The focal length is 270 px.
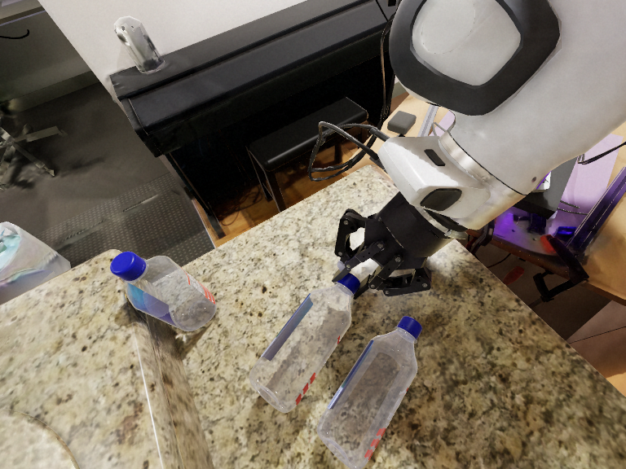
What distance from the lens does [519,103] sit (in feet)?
0.60

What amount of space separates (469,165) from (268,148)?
1135 millimetres

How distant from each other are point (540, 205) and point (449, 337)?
0.38 m

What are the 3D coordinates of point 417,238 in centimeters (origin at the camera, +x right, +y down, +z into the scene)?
(10.3, 0.4, 26.3)

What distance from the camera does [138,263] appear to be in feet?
0.99

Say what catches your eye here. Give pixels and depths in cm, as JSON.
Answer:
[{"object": "water bottle", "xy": [360, 392], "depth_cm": 30.5}, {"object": "small grey block", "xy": [398, 119], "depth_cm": 79.5}]

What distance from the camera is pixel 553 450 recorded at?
305mm

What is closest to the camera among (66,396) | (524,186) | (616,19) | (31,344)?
(616,19)

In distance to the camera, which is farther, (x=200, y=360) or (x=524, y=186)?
(x=200, y=360)

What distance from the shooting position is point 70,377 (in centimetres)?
30.0

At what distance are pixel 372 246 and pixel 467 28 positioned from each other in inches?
8.03

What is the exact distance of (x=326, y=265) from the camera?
46.5cm

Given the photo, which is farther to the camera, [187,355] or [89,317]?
[187,355]

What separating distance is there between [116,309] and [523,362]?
1.736 ft

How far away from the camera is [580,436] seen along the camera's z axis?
12.17 inches

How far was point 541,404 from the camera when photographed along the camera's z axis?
329 millimetres

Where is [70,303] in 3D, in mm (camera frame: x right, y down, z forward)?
(-317, 90, 352)

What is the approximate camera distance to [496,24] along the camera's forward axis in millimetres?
167
